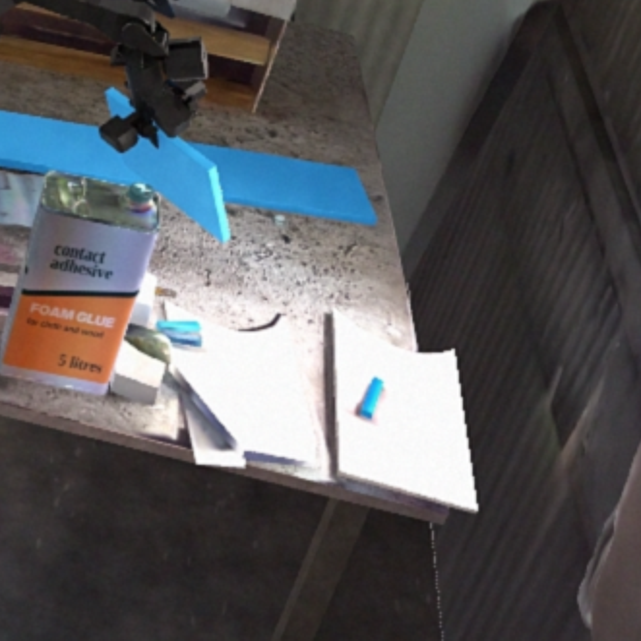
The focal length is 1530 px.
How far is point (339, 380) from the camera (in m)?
2.497
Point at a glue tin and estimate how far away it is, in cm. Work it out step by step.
Location: (80, 310)
Endpoints: (52, 385), (107, 182)
Size in the image = √((107 - 52)² + (385 - 182)²) = 210 px
Physical size ≈ 31.9 cm
Distance from the camera = focal length · physical size / size in the image = 1530 · 31.9 / 210 = 232.4 cm
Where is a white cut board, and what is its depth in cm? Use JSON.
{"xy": [258, 388], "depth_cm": 241.9}
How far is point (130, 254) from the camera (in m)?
2.164
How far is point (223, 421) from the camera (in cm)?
230.5
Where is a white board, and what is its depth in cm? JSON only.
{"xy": [417, 419], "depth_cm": 247.5}
